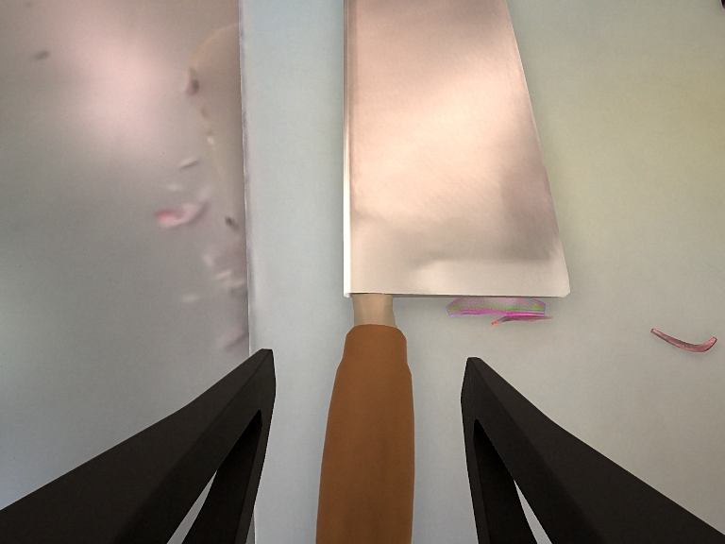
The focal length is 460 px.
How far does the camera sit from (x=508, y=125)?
0.662 feet

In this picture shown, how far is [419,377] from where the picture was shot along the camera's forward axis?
171 mm

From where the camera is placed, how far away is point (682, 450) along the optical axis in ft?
0.528

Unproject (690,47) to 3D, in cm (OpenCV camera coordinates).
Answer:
(16.8, -11.5, 23.4)

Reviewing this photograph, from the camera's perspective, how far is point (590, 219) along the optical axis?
0.643ft

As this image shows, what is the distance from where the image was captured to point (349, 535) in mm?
126

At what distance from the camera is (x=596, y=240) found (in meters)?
0.192

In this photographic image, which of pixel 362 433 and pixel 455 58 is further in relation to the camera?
pixel 455 58

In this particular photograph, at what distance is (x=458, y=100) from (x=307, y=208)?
8.5 centimetres

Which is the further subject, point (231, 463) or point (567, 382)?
point (567, 382)

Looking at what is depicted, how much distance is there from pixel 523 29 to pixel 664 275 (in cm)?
14.4

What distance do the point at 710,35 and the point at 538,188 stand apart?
0.487 ft

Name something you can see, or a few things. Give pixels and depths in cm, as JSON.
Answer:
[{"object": "steel cleaver", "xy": [429, 98], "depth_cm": 20.9}]

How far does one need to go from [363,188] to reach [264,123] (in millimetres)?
67

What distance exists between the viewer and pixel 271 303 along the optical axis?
18.2 centimetres

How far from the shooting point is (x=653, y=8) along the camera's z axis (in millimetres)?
244

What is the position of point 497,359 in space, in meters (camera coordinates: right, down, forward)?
(0.051, 0.033, 0.173)
